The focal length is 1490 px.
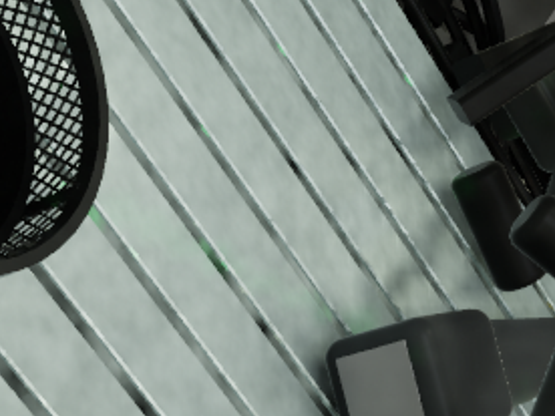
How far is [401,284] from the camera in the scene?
1.782 feet

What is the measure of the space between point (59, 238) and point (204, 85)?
0.719ft

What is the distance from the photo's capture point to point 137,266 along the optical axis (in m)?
0.44

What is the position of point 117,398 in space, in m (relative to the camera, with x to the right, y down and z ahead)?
(-0.044, 0.053, 0.412)

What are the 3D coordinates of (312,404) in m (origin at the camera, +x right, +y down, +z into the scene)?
(0.011, 0.064, 0.481)

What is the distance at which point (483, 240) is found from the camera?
582 millimetres

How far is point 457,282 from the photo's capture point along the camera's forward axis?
57.5 cm

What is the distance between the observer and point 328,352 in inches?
19.09

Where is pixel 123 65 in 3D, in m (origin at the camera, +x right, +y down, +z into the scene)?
(-0.047, -0.044, 0.456)

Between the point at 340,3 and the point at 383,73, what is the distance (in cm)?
3.2

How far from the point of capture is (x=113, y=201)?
0.43 meters

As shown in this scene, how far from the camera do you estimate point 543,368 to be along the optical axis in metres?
0.54

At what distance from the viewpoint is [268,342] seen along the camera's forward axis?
0.47 meters

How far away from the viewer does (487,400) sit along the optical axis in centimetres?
48.2

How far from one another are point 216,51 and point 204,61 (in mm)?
12
